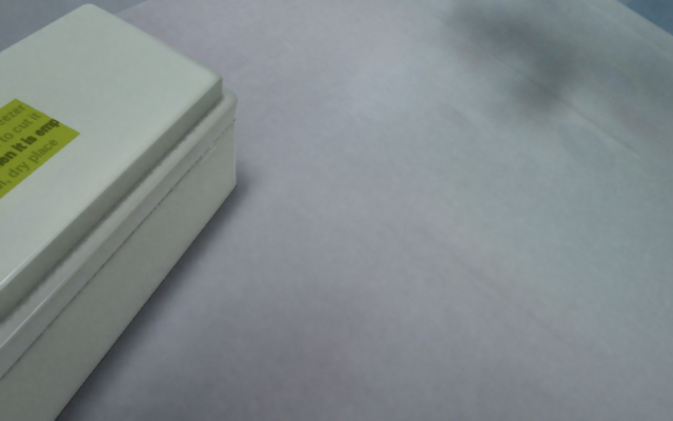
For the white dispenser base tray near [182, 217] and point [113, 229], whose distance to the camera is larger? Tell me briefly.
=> The white dispenser base tray near [182, 217] is farther.
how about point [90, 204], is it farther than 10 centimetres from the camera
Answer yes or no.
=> Yes
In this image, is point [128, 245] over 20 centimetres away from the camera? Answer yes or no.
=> No
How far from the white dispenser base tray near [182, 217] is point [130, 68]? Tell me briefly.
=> About 7.0 centimetres apart.
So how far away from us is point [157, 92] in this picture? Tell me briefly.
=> 17.3 centimetres or so.
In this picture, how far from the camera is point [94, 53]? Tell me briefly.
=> 17.4 centimetres, roughly.
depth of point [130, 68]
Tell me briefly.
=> That's 17.5 centimetres.
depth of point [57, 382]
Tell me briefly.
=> Somewhere near 16.0 centimetres.
